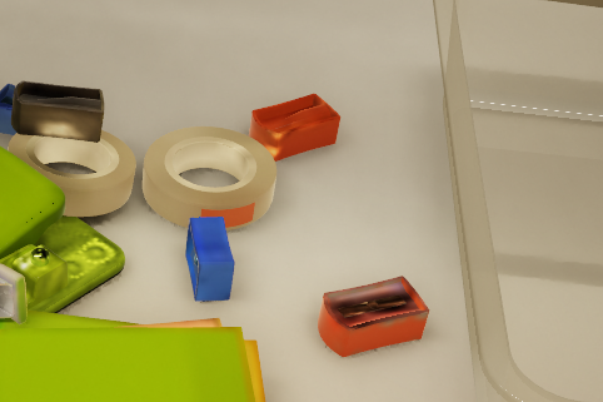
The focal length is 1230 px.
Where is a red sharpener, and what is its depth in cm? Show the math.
Pixel: (400, 308)
Edge pixels: (317, 328), (426, 304)
Size in pixels = sqrt((426 - 317)**2 + (328 - 304)**2) = 112 px
Actual size ~ 3.7 cm
Depth = focal length * actual size / size in pixels = 1230 * 3.7 / 112 = 40.6 cm
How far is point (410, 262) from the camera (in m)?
0.445
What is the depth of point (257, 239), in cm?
44.9
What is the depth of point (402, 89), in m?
0.527
